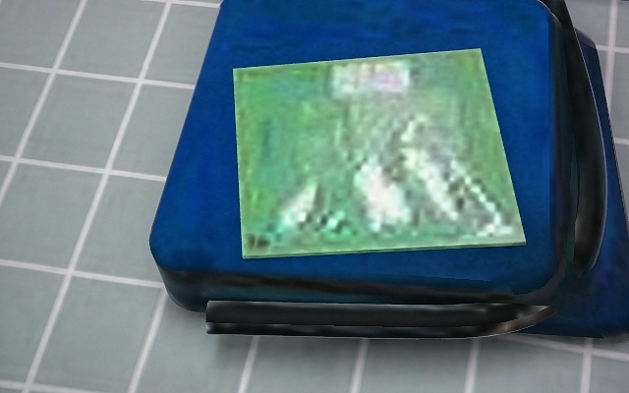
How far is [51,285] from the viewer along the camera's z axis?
0.441 m

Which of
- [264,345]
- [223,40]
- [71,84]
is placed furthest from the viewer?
[71,84]

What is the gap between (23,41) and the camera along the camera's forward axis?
51.3 centimetres

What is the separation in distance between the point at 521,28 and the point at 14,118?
0.210 metres

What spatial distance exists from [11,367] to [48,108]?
120mm

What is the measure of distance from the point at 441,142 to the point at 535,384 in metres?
0.090

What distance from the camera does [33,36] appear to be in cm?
51.5

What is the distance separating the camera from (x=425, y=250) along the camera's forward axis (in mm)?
390

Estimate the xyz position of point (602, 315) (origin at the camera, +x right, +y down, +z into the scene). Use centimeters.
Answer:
(9.8, 4.1, 40.0)

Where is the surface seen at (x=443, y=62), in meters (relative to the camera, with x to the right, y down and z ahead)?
(0.048, -0.049, 0.434)

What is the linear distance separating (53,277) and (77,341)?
0.030 meters

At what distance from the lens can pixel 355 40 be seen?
1.461 feet

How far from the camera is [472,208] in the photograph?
15.60 inches

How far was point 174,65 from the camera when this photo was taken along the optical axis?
501mm

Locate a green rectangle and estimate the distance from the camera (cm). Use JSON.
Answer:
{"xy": [343, 140], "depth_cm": 41.6}

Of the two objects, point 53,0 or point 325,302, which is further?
point 53,0

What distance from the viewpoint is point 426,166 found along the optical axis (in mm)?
407

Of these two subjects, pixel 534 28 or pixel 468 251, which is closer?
pixel 468 251
